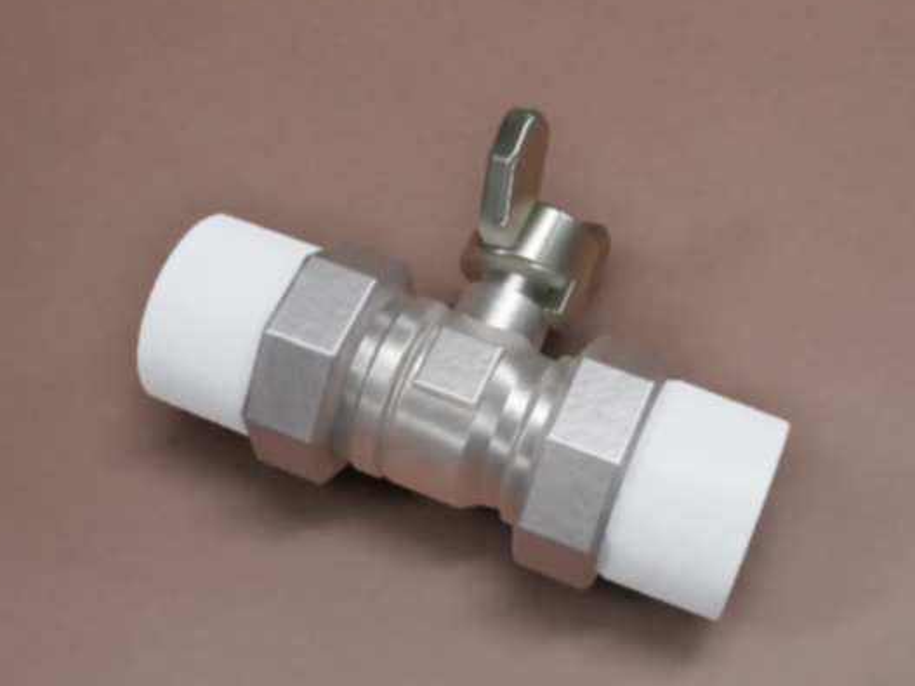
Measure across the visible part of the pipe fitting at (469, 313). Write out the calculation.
True size ≈ 9.2 cm
Edge pixels: (220, 213), (784, 440)
Size in pixels = √((784 − 220)² + (440 − 213)²) = 608 px
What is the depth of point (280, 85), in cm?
25.9
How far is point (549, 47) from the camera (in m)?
0.265
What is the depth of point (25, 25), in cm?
26.6
